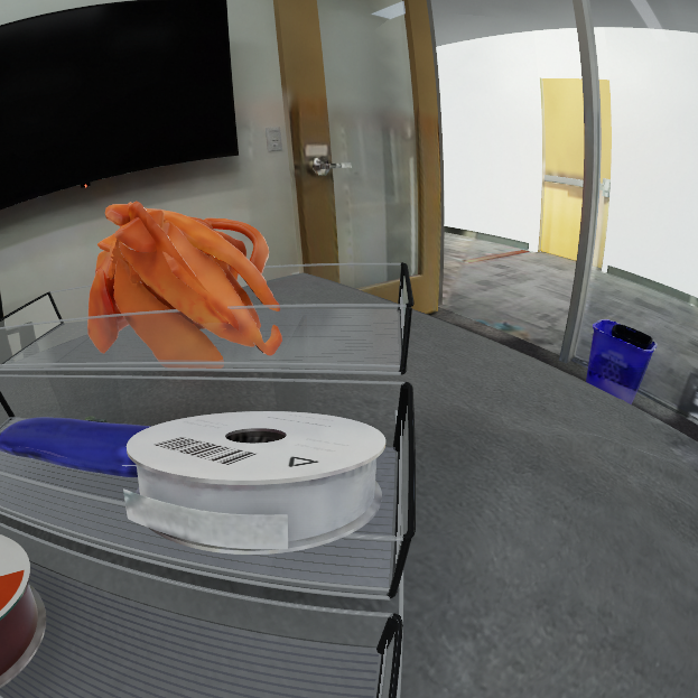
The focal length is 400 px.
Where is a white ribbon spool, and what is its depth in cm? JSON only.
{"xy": [224, 466], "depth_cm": 9.5}
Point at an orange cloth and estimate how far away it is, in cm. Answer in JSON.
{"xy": [156, 263], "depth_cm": 14.4}
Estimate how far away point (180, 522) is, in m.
0.091
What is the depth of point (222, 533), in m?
0.088
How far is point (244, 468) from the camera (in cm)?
9.4
